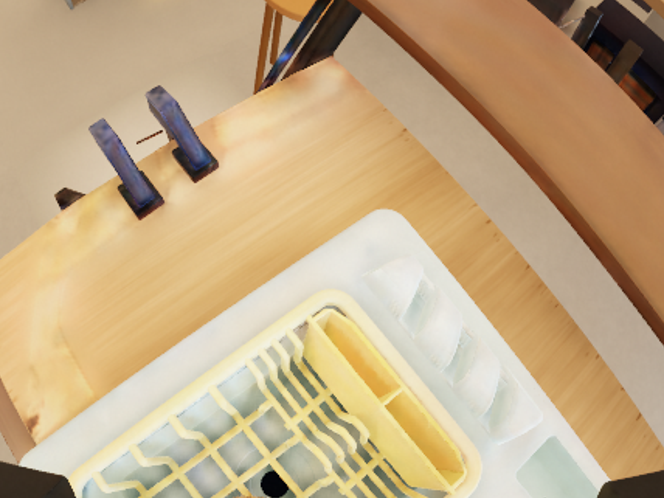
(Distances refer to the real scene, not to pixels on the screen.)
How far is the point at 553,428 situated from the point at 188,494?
0.701ft

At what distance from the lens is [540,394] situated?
0.762 ft

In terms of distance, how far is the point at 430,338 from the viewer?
0.737 ft

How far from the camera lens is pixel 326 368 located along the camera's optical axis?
0.242 m

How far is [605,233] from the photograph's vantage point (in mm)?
263

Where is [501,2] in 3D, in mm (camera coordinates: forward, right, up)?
(340, 143, 209)

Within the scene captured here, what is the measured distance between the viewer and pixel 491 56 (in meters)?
0.309

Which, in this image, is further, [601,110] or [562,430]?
[601,110]

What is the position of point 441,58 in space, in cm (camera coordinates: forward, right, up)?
(30.1, 7.6, 13.3)

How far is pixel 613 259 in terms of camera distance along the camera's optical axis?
25.9cm

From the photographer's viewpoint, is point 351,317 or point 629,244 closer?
point 351,317

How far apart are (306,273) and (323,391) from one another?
0.223 ft

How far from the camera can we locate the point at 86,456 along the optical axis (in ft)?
0.639

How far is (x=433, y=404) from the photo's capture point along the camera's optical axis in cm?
21.8

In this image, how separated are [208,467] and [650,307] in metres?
0.293

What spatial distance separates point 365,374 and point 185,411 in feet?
0.318

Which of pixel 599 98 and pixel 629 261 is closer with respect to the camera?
pixel 629 261
